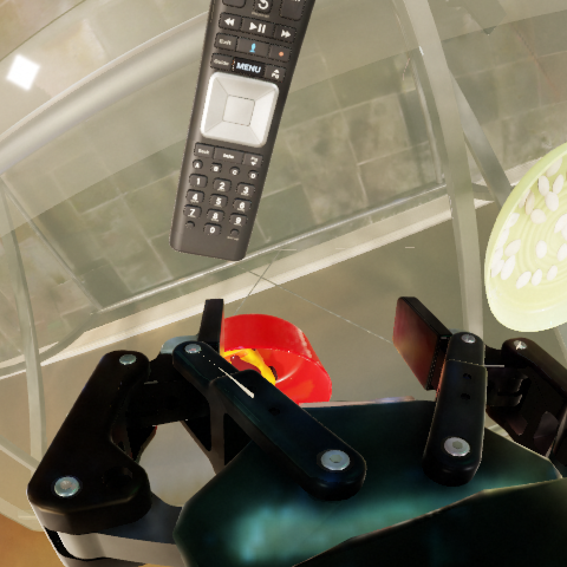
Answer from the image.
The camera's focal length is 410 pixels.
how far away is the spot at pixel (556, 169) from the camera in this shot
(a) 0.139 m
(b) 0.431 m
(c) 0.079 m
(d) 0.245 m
d
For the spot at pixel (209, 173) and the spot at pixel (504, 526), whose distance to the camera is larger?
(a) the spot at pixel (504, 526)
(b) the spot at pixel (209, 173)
b
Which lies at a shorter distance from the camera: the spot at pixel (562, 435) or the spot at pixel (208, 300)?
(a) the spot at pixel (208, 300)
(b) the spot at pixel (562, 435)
b
